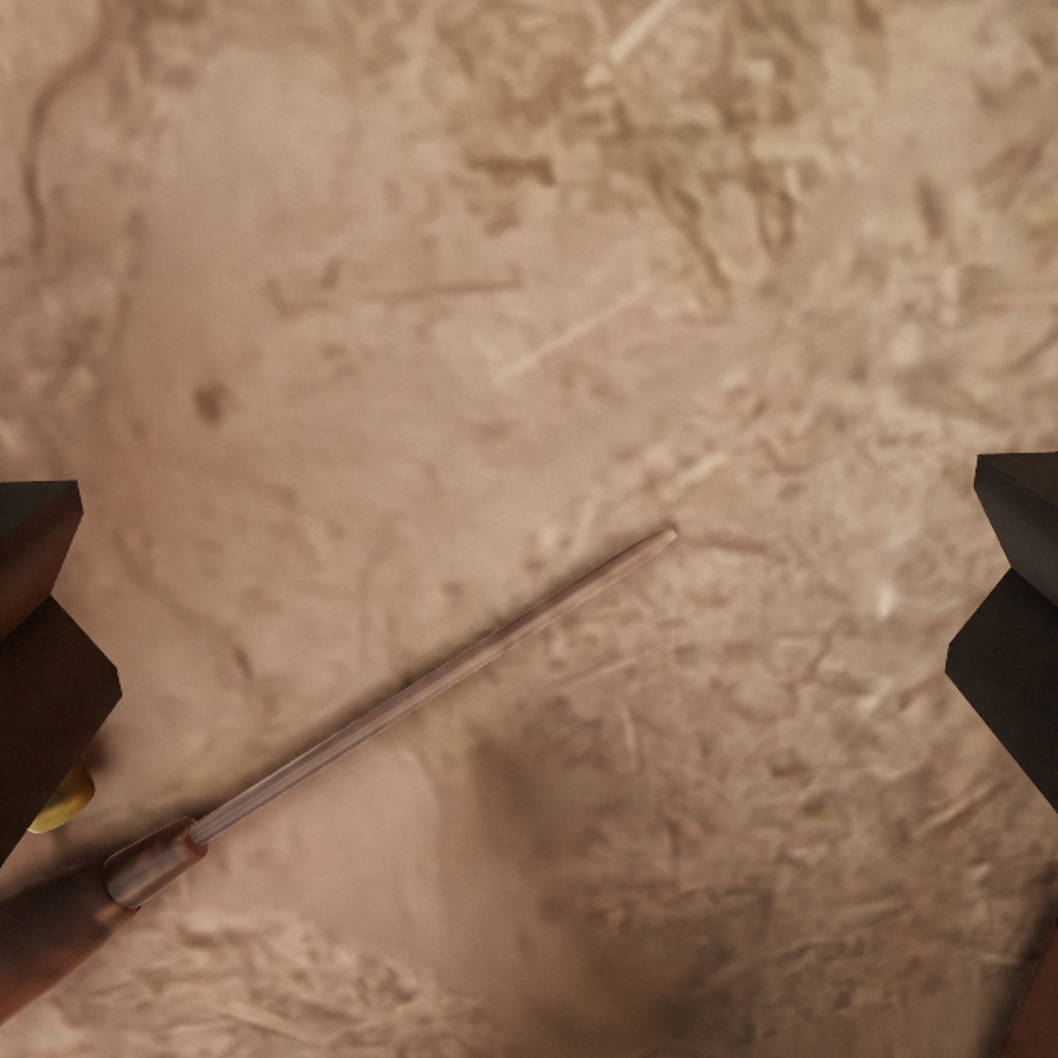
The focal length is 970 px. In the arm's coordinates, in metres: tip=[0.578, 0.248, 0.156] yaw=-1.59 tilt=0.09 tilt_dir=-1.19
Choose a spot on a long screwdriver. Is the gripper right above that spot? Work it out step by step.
Long screwdriver: at (32, 948)
Spot straight below the gripper: (467, 297)
Gap right in the image ≈ -0.150 m
Gap up in the image ≈ -0.197 m
Image right, in the arm's axes = (cos(yaw), sin(yaw)) = (cos(-1.59), sin(-1.59)) = (-0.019, -1.000)
Image up, in the arm's axes = (-sin(yaw), cos(yaw)) = (1.000, -0.019)
Move = gap right × image right + gap up × image up = -0.150 × (-0.019, -1.000) + (-0.197) × (1.000, -0.019) = (-0.194, 0.154) m
Goal = tip + move = (0.578, 0.248) + (-0.194, 0.154) = (0.384, 0.402) m
Distance to move = √((-0.194)² + 0.154²) = 0.248 m
Lined up (within 0.02 m)? 0.248 ≥ 0.02, so no
